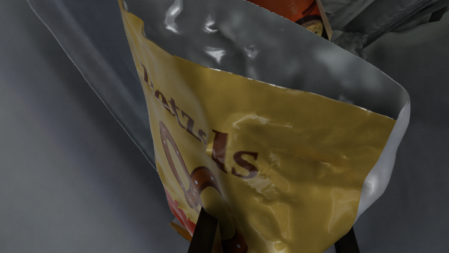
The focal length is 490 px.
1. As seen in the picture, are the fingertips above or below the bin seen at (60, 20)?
In the picture, the fingertips are below the bin seen at (60, 20).
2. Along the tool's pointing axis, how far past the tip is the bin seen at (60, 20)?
17.2 cm forward.
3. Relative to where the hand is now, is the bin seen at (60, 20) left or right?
Should be left.
